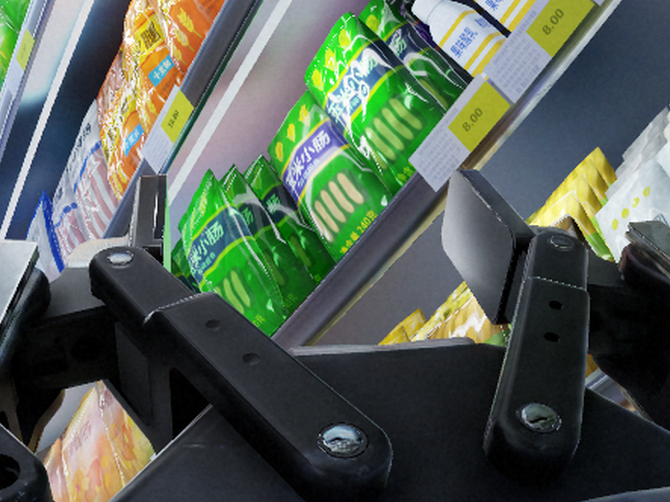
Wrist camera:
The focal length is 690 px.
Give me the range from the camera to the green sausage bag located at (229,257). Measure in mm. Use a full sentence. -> The camera is separated from the green sausage bag located at (229,257) by 704 mm.
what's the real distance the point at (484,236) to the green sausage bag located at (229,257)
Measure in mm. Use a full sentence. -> A string stretched from the point at (484,236) to the green sausage bag located at (229,257) would measure 569 mm.
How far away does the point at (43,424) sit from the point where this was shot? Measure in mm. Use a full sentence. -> The point at (43,424) has a depth from the camera of 111 mm.
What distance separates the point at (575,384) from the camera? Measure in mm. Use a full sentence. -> The point at (575,384) has a depth from the camera of 89 mm.
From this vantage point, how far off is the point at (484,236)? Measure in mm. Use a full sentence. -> Seen from the camera, the point at (484,236) lies at a depth of 152 mm.
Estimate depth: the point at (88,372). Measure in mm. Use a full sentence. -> The point at (88,372) appears at a camera distance of 115 mm.
